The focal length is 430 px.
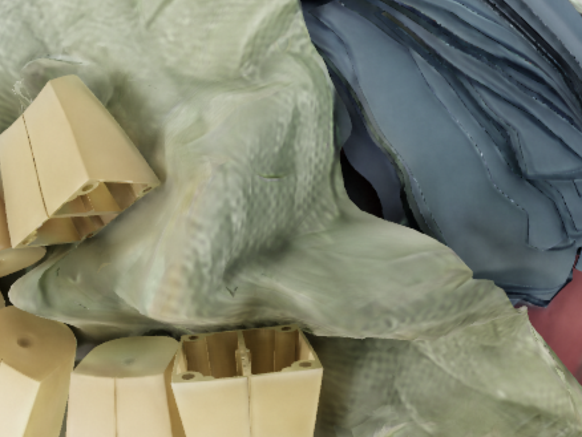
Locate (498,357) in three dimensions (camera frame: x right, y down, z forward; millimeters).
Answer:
(111, 71, 201)

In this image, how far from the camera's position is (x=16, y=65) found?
0.562ft

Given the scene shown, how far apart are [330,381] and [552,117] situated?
164 millimetres

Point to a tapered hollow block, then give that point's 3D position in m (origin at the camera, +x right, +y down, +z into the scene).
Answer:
(45, 175), at (-0.099, -0.018, 0.155)

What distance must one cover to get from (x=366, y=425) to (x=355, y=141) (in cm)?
13.6

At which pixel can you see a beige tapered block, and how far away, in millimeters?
(270,432), 154 millimeters

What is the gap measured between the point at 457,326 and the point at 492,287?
0.060 feet

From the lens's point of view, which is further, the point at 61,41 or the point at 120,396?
the point at 61,41

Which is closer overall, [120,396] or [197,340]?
[120,396]

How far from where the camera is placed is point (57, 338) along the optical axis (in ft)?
0.598

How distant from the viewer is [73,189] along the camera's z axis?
148mm

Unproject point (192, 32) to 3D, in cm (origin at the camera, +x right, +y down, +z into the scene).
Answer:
(-4.4, -8.8, 18.6)

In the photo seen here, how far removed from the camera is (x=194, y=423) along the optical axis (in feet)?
0.484

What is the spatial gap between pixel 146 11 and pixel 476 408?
9.96 inches

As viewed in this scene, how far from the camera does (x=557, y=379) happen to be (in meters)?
0.176

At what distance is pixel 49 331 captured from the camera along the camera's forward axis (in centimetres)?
18.3

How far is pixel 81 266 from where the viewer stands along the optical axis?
0.601 ft

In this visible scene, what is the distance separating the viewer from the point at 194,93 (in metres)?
0.190

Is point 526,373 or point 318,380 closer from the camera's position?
point 318,380
